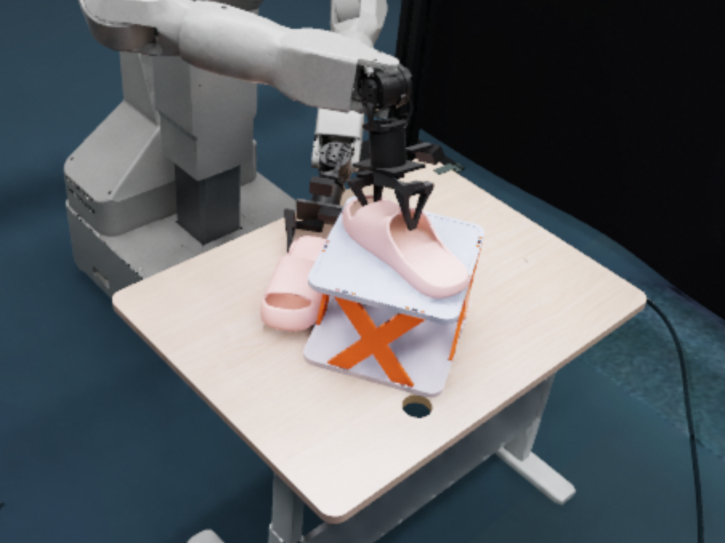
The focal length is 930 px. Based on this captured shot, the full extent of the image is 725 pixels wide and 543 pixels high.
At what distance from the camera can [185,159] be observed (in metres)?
2.177

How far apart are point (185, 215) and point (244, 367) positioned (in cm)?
90.6

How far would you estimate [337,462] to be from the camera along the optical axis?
4.547 feet

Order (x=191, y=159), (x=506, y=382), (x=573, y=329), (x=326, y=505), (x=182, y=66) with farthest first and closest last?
(x=191, y=159), (x=182, y=66), (x=573, y=329), (x=506, y=382), (x=326, y=505)

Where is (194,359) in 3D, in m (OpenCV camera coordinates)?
(-0.275, 0.145, 1.524)

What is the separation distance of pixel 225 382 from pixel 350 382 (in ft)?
0.663

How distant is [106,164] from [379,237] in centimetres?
108.3

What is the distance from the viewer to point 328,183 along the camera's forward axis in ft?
5.579

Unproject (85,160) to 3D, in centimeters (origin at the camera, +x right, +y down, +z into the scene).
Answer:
(-69.1, -27.6, 233.0)

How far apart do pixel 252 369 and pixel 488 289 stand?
0.482 metres

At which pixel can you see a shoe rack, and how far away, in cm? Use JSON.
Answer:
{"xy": [384, 327], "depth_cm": 144.1}

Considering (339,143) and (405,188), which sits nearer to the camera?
(405,188)

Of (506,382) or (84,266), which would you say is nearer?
(506,382)

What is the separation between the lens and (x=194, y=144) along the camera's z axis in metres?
2.117

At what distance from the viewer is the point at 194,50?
4.656 feet

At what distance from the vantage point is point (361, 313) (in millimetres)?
1436

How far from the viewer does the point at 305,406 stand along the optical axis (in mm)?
1467

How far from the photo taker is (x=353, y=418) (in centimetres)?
145.5
